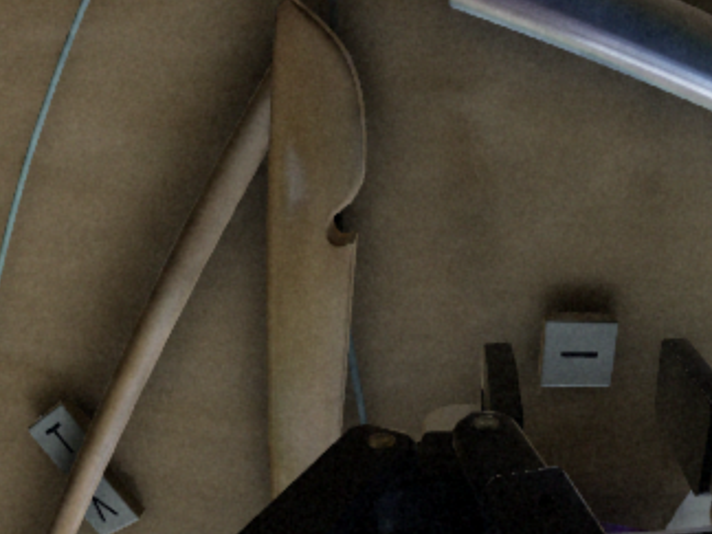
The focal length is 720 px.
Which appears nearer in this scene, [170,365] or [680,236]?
[680,236]

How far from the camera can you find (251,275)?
0.186 m

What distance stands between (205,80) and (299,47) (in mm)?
35

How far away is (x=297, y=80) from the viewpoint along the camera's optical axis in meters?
0.151

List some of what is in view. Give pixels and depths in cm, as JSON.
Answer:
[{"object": "brown coat hanger", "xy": [302, 354], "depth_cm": 17.2}]

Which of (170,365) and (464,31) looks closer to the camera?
(464,31)

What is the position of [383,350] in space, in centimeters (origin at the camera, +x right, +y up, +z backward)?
(0.7, -2.2, -18.8)

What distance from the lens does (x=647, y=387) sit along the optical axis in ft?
0.599

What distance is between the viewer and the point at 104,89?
17.6cm

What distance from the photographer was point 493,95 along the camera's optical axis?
16.5cm

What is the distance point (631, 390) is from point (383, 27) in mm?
116

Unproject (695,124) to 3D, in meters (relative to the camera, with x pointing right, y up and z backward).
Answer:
(0.084, 0.035, -0.160)

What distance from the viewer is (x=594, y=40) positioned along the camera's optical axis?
13.8 centimetres

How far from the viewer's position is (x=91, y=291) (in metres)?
0.194

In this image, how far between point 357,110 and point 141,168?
6.4 cm

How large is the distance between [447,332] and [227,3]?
10.1 centimetres

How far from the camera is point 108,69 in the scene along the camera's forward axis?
17.5 cm

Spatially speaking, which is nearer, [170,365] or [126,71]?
[126,71]
